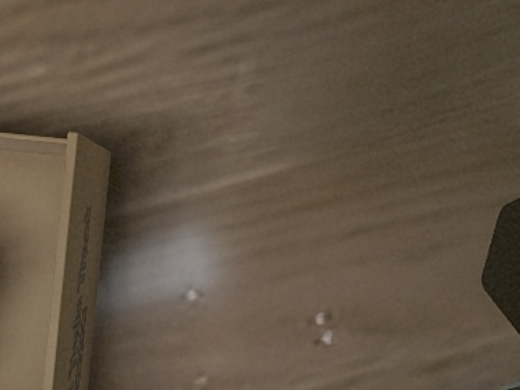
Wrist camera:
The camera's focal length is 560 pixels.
How much approach distance remains between the fingertips and the point at (149, 49) in mm? Digits only.
168
Determine how far the end effector tips are from the point at (342, 148). Answer in mm. Digits only.
165
Where does the point at (149, 49) sit, left or right, with respect to the gripper?
left
